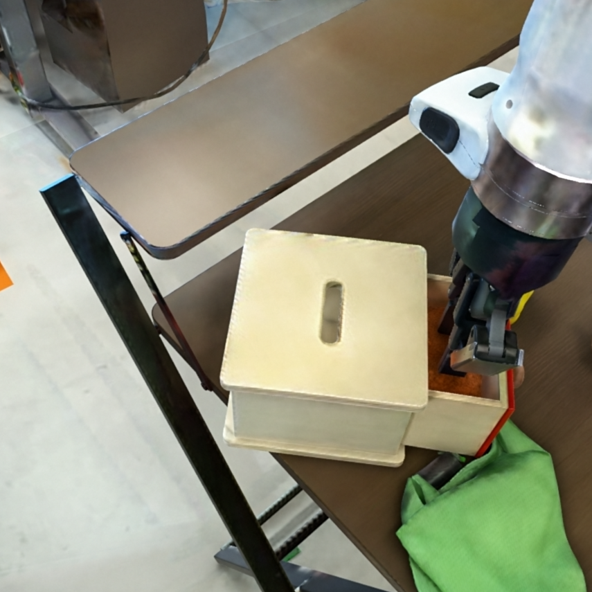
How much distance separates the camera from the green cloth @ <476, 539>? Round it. roughly 56 centimetres
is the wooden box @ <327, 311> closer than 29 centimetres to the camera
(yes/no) no
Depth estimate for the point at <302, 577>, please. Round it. roughly 87 centimetres
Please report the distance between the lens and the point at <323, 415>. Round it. roughly 57 centimetres
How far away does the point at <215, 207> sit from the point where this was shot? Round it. roughly 61 centimetres
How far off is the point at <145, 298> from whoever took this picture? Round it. roughly 157 centimetres
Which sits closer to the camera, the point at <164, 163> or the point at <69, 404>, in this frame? the point at <164, 163>
